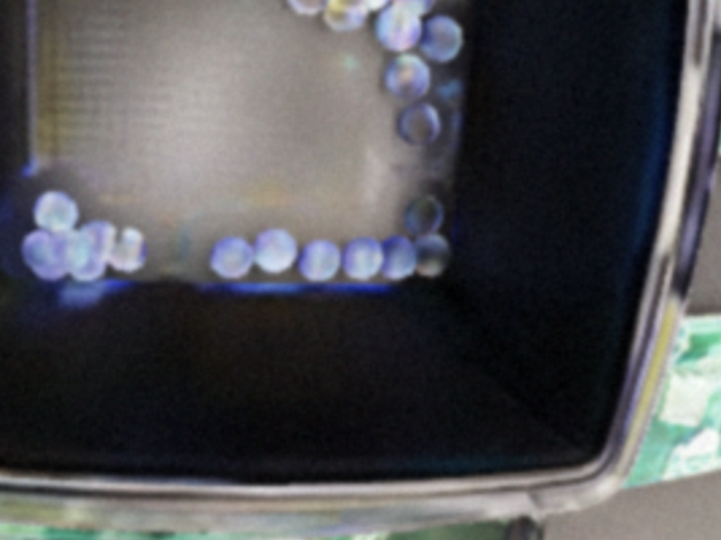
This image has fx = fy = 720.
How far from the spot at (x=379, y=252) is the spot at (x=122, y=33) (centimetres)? ~5.9cm
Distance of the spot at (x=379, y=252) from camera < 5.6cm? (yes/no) no
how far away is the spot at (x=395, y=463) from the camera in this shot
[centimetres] ~9.9cm
